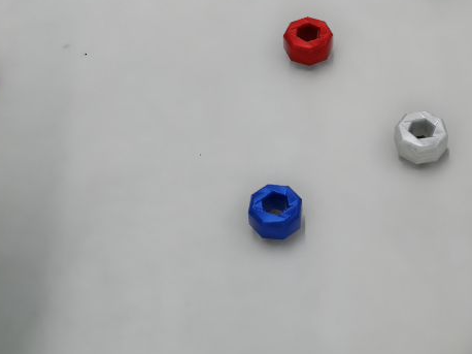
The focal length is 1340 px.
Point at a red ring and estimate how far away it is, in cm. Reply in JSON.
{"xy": [310, 26], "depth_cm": 52.1}
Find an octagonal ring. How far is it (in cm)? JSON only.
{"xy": [424, 127], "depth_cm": 48.9}
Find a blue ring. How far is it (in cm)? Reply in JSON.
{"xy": [278, 199], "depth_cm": 46.8}
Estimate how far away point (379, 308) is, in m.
0.446
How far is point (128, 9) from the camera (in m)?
0.546
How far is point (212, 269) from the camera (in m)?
0.459
